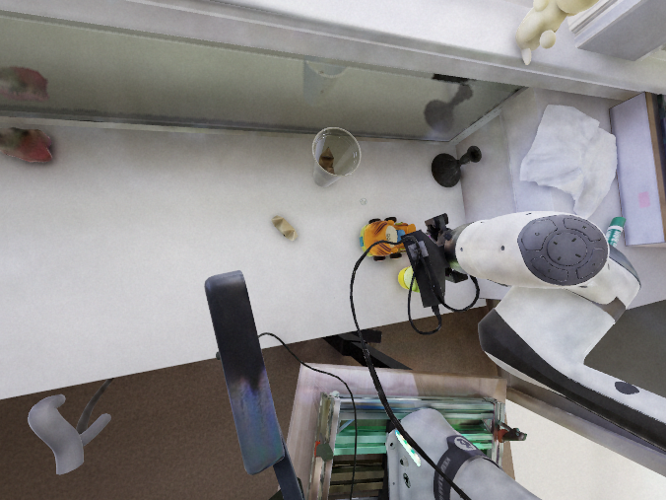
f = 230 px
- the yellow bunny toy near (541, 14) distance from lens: 31.7 cm.
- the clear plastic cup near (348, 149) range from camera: 48.4 cm.
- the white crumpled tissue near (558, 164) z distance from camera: 43.9 cm.
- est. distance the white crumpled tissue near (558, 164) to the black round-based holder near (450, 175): 22.6 cm.
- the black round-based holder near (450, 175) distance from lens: 64.2 cm.
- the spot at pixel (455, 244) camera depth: 36.4 cm.
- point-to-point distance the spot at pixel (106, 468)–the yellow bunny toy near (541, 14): 196.3 cm.
